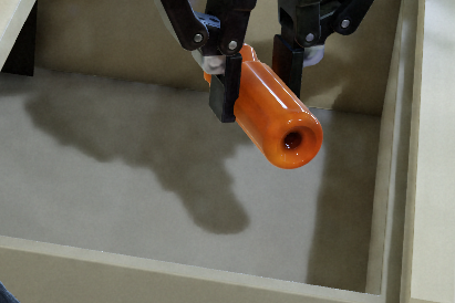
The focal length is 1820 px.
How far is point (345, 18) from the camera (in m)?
0.878
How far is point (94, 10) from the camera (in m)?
1.074
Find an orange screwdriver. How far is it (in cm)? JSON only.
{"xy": [262, 89], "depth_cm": 87.7}
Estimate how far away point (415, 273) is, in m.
0.730
